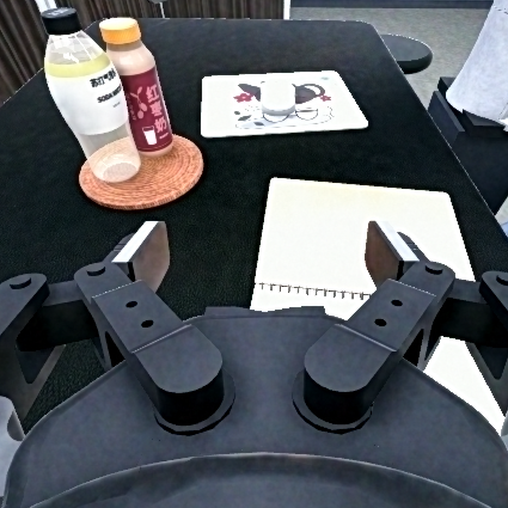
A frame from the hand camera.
Which way, and how far, should the hand shift sideways to be centered on the white mouse at (276, 102)? Give it in m. Number only. Count right as positive.
+0.012

How far off is the clear bottle at (106, 134) from the hand's fingertips? Give it in m. Number only.
0.303

How far in front of the end effector tip, along its axis, is the orange woven round coaster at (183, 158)? Give it in m. Number only.
0.329

Are my fingertips within 0.2m of the point at (93, 244)?
no

vertical gripper-frame offset to the white mouse at (276, 102)? Give it in m. Number only. Count up as positive.
+0.025

How far do I shift left or right to line up with the orange woven round coaster? Give it in m. Number only. Use signs: + is right.
-0.116

